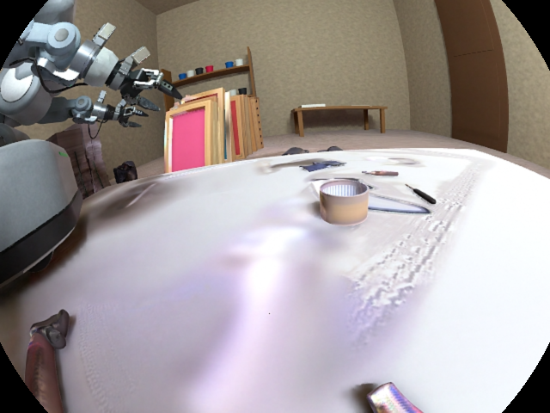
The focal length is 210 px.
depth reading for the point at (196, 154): 1.07 metres
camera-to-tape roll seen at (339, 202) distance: 0.30 metres
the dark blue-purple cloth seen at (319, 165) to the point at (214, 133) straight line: 0.67 metres
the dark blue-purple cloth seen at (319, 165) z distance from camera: 0.66 metres
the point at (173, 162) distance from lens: 1.11 metres
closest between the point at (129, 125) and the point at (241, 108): the point at (129, 125)
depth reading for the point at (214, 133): 1.06 metres
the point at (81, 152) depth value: 0.85 metres
